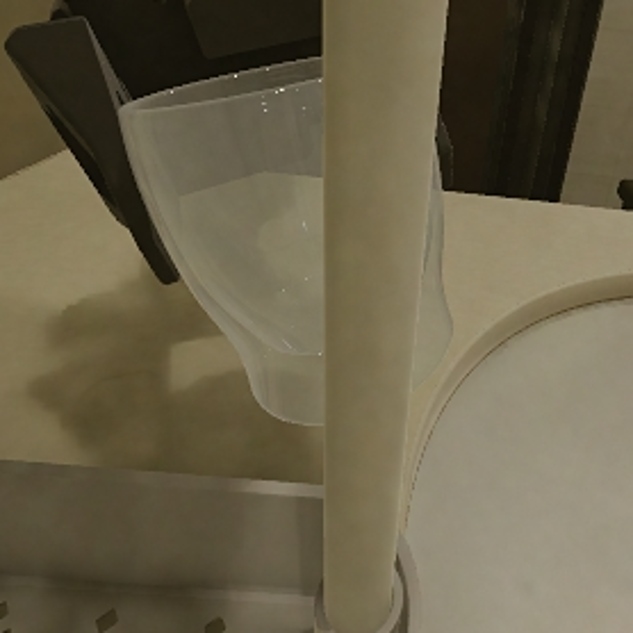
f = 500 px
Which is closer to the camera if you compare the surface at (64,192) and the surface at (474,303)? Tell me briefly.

Looks like the surface at (474,303).

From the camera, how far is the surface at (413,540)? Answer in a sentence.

The camera is 235 mm from the surface at (413,540).

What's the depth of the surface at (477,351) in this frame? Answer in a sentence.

I'd estimate 256 mm.

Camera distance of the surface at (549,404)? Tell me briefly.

Somewhere near 300 mm.

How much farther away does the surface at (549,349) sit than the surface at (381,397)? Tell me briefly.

About 216 mm further away.

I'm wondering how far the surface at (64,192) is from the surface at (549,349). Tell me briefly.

Roughly 339 mm.

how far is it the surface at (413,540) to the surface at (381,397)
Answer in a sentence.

I get 175 mm.

